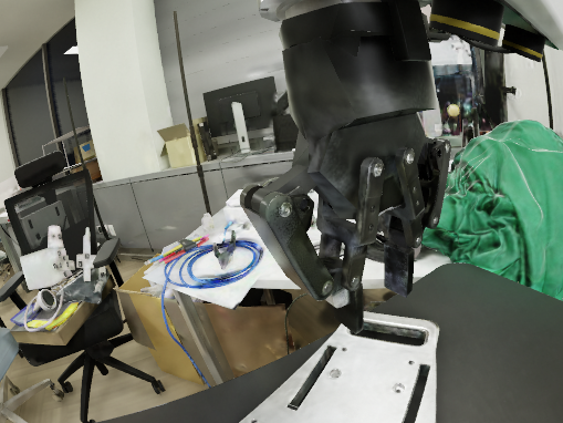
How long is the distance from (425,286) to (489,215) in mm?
190

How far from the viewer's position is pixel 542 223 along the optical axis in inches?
14.86

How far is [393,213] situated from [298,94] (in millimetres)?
91

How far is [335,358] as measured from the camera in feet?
0.997

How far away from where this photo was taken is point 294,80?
0.119 m

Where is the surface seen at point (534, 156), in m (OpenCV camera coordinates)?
(0.491, -0.104, 0.418)

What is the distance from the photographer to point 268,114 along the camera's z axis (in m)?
1.870

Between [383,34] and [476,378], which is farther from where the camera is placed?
[476,378]

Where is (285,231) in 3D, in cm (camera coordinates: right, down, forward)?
(0.2, 0.8, 11.6)

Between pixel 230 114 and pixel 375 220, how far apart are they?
1957 mm

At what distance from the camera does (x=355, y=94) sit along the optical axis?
0.105 metres

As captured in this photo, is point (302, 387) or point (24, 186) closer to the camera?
point (302, 387)

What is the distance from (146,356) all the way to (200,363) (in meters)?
0.504

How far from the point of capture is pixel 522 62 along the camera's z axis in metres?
1.182

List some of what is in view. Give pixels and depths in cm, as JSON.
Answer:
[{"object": "silver metal plate", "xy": [378, 392], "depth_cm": 24.5}, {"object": "shallow cardboard box", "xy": [35, 321], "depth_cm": 80.4}, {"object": "screen", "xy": [229, 115], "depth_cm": 193.8}]

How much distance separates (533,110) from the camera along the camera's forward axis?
126.0cm

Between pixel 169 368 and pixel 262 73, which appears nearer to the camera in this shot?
pixel 169 368

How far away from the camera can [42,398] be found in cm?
100.7
